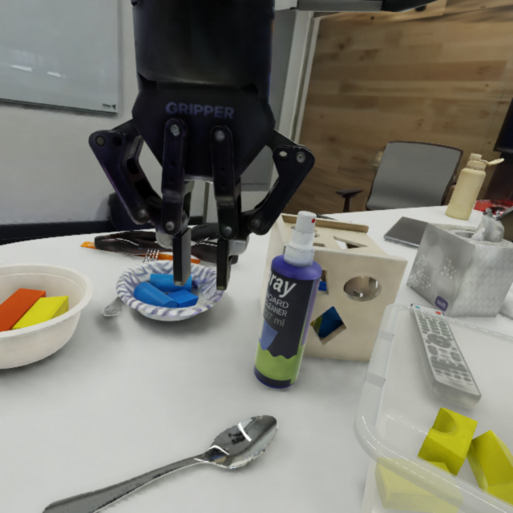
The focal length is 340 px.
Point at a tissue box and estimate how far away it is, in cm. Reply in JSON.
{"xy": [473, 287], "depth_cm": 55.4}
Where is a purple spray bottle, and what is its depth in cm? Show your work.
Position in the image: (275, 343)
Endpoints: (262, 318), (309, 327)
Apparent size = sqrt((309 - 262)^2 + (327 - 318)^2) = 48 px
Physical size: about 4.9 cm
Distance = focal length * physical size / apparent size = 340 * 4.9 / 48 = 34.7 cm
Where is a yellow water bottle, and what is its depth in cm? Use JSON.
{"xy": [471, 180], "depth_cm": 133.3}
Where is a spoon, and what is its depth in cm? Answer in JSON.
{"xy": [243, 439], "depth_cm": 29.2}
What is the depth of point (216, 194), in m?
0.199
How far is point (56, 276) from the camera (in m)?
0.414
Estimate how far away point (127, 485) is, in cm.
24.4
